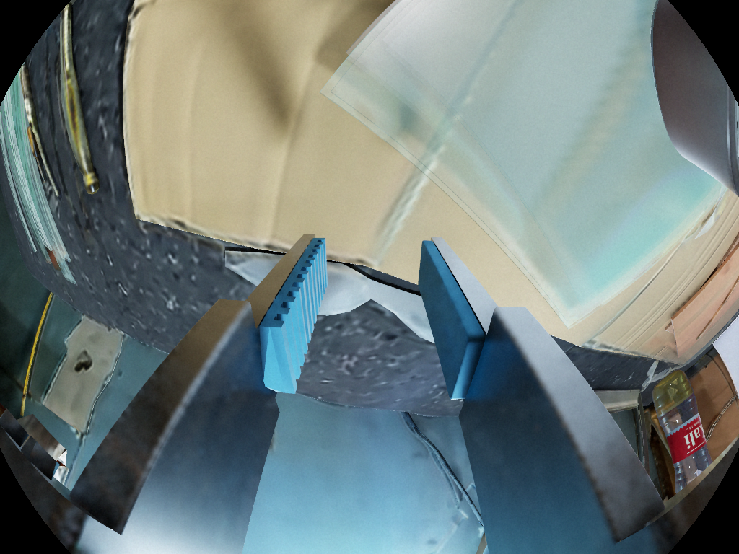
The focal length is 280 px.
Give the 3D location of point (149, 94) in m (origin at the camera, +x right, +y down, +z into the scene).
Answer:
(-0.097, -0.081, 0.078)

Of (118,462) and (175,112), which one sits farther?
(175,112)

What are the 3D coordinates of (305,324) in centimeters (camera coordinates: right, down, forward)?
(-1.4, 1.1, 6.2)

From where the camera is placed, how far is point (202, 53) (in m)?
0.071

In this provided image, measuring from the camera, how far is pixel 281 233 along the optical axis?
0.130 m

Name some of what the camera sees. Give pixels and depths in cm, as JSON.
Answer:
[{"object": "dark olive-yellow rod", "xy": [83, 145], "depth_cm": 8.5}, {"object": "clear bottle", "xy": [665, 389], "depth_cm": 29.8}, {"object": "glass strip", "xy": [66, 274], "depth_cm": 15.8}]

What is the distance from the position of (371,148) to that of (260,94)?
49 millimetres

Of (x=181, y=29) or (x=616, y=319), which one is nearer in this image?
(x=181, y=29)

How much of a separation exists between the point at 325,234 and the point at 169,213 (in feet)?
0.287

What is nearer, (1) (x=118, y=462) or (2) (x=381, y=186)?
(1) (x=118, y=462)

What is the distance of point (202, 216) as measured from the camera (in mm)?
123

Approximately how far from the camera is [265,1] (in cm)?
6.0

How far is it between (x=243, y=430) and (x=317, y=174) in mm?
100

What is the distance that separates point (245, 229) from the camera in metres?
0.128

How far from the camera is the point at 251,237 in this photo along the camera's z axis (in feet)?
0.432

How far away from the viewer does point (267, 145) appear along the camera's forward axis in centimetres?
10.1

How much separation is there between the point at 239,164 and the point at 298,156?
2.7 cm

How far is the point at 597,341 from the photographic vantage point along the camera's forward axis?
19.3 centimetres
